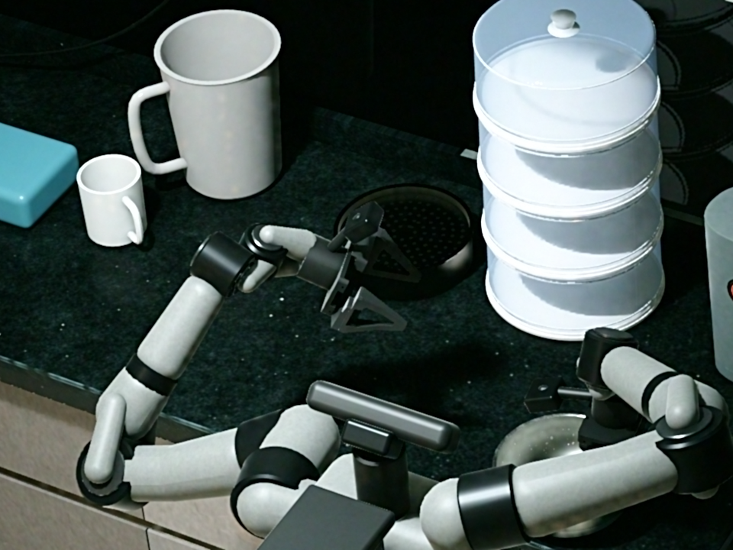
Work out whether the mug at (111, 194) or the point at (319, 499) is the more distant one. The mug at (111, 194).
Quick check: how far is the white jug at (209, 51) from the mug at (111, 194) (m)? 0.27 m.
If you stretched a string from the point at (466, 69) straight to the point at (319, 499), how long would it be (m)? 1.05 m.
